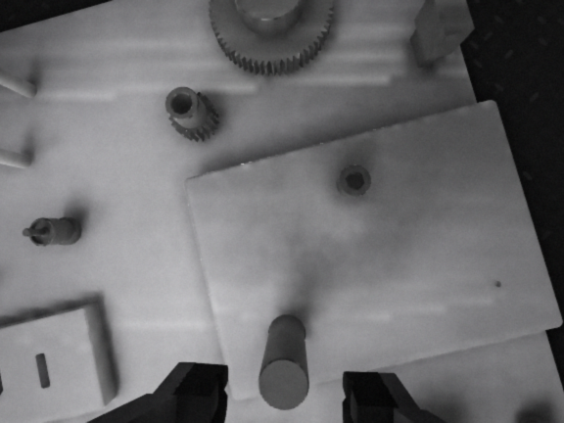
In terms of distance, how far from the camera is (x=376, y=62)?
132mm

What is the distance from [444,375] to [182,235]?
149 millimetres

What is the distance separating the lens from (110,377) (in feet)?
0.423

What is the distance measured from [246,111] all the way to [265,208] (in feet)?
0.183

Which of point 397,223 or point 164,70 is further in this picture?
point 164,70

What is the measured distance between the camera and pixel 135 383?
13.0 centimetres

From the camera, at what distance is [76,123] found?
0.138 m

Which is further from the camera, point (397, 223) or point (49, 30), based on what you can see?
point (49, 30)

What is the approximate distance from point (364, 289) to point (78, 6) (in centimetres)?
22.5

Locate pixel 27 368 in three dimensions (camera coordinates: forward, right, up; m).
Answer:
(0.125, -0.126, -0.078)

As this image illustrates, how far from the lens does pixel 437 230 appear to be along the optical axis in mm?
113

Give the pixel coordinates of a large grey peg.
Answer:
(287,357)

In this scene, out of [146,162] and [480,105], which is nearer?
[480,105]

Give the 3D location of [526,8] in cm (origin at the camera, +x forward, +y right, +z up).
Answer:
(13.6, 13.2, 11.0)

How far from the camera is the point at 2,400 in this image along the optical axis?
12.5cm

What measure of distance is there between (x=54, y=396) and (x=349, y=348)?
0.145 meters

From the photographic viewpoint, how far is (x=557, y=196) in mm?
131

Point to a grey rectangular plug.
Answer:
(456, 21)

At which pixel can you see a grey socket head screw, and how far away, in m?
[353, 184], 0.106 m

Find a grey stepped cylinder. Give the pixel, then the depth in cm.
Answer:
[43,229], 12.0 cm

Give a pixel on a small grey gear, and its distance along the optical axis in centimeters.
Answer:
[191, 121], 11.7 centimeters

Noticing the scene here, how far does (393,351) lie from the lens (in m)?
0.112
